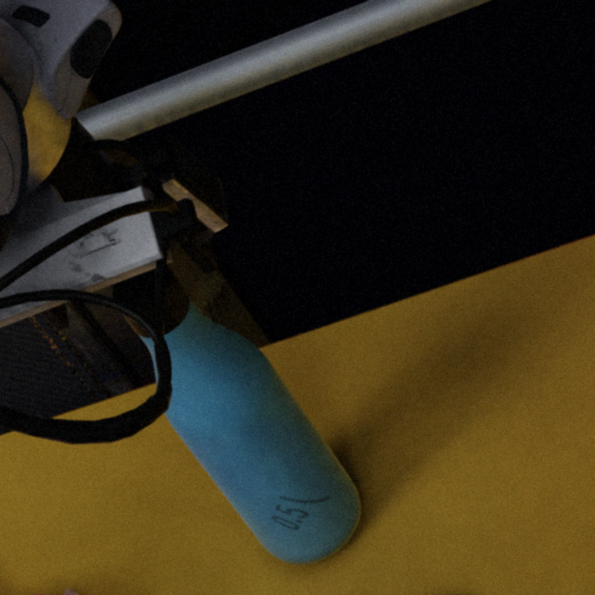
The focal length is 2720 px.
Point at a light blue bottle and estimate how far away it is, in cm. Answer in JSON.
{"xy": [263, 440], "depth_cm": 161.5}
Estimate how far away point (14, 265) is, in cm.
135.8
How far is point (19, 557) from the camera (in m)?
1.83
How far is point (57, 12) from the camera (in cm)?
138.6
